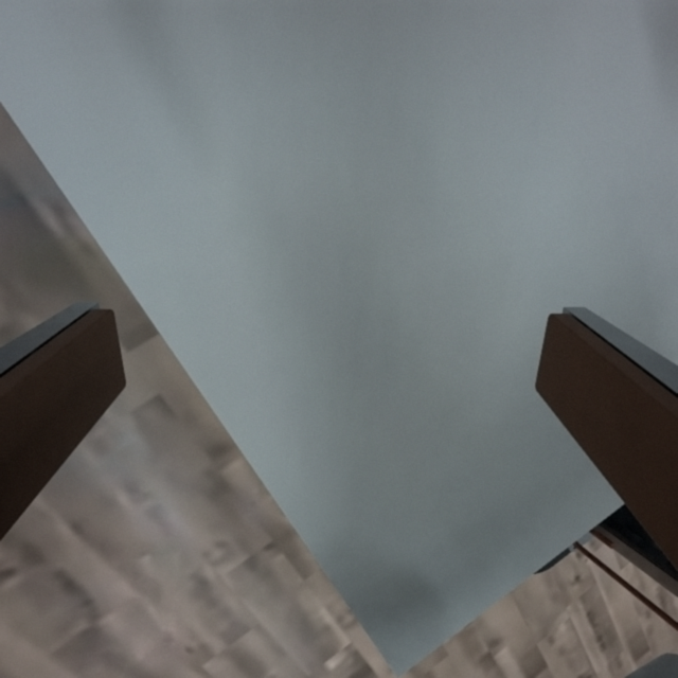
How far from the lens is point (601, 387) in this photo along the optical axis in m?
0.068

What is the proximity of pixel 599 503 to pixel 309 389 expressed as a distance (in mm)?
172

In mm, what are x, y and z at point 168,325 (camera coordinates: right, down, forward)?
(-55, -4, 159)

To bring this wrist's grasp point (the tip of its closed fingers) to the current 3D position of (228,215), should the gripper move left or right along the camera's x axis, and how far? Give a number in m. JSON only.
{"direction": "left", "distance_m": 0.034}

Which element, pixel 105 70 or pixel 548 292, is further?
pixel 548 292

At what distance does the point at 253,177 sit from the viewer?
15.6 cm

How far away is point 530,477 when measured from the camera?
0.230m

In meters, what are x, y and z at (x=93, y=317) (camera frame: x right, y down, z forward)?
(-0.039, -0.003, 0.079)

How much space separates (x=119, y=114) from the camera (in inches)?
5.52

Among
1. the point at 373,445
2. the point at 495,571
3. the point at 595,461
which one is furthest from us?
the point at 495,571

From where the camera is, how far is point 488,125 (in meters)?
0.179

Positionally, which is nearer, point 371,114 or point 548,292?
point 371,114

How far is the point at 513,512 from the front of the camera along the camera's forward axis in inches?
9.12

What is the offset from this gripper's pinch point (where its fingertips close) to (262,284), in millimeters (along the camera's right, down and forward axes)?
(-25, -20, 78)

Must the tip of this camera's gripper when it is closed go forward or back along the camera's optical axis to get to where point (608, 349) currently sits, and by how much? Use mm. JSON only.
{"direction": "back", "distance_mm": 17}

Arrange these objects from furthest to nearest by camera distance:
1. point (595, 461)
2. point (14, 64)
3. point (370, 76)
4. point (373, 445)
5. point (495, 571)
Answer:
point (495, 571) → point (373, 445) → point (370, 76) → point (14, 64) → point (595, 461)

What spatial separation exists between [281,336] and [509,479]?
5.08 inches

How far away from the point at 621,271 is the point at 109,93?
20.8 cm

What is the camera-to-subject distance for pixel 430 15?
6.39 inches

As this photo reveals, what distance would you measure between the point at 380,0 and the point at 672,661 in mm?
240

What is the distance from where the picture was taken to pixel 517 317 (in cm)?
20.4

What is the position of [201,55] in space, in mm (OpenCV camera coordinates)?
(-40, -82, 143)

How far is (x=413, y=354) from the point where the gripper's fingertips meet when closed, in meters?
0.109

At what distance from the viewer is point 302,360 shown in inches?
6.98

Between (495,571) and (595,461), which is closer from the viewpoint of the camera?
(595,461)

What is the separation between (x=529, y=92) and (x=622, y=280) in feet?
0.305

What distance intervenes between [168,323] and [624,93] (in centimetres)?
19.5
